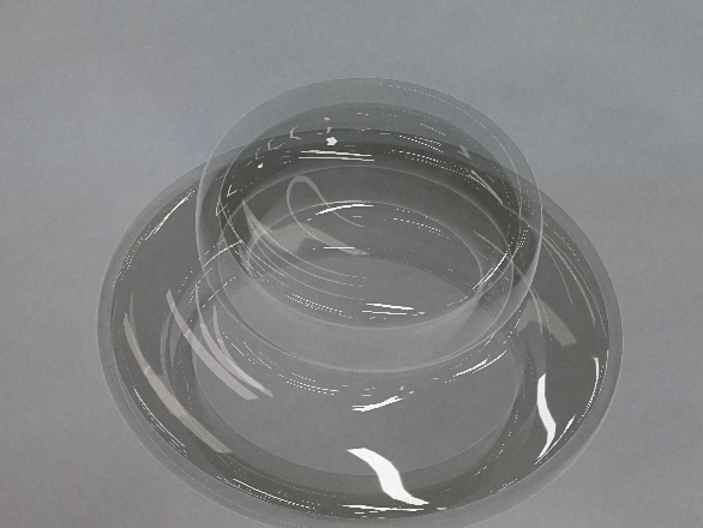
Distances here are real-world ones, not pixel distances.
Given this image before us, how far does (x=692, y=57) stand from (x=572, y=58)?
26 millimetres

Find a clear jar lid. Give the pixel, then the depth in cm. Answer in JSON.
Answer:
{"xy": [277, 383], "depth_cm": 46.5}

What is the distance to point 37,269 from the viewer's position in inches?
20.40

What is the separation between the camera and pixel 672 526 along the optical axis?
0.48 metres

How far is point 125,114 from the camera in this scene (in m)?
0.55

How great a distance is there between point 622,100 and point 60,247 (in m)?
0.12

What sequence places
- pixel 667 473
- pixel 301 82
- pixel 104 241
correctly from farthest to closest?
pixel 301 82 > pixel 104 241 > pixel 667 473

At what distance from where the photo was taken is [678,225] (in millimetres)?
536

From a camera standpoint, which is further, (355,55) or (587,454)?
(355,55)

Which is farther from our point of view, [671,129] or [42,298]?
[671,129]

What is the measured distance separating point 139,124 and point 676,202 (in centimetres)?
11.2

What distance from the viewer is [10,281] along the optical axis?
516 millimetres

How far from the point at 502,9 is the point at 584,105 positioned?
0.03 m

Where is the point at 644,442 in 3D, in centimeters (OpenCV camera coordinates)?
(5.5, 3.4, 49.7)

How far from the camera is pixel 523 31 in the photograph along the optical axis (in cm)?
57.3

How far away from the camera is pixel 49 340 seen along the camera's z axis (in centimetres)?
50.6

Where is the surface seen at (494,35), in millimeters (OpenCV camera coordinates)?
(31, -49, 572)

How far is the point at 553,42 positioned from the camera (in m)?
0.57
